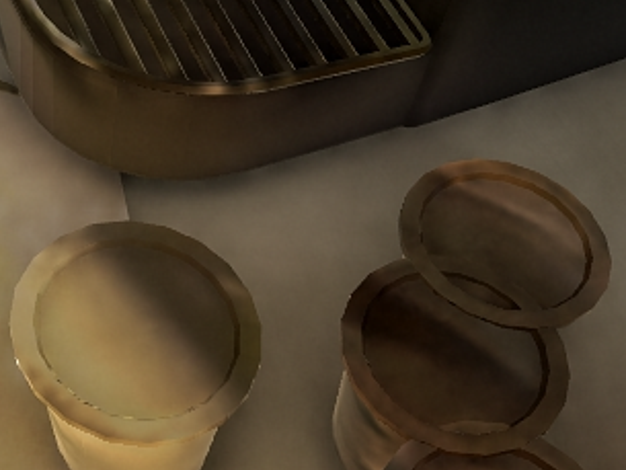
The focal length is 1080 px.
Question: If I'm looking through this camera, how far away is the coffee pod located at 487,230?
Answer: Around 0.276m.

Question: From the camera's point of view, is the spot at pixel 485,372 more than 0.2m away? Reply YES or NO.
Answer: YES

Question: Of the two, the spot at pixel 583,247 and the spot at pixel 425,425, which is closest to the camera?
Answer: It looks like the spot at pixel 425,425 is nearer.

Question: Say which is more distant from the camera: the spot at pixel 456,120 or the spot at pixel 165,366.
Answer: The spot at pixel 456,120 is further away.

